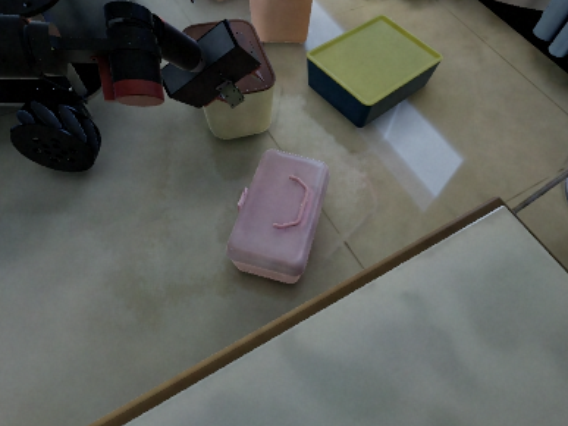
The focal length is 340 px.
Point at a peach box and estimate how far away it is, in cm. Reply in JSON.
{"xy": [286, 22], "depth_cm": 97.5}
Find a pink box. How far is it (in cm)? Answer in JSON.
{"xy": [278, 182], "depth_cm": 67.4}
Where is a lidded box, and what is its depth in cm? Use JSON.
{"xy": [363, 115], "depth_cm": 86.0}
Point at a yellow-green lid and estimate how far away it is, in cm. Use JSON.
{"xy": [366, 47], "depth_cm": 92.5}
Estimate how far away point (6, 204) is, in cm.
74.1
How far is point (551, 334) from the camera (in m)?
0.252
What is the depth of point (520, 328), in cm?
25.2
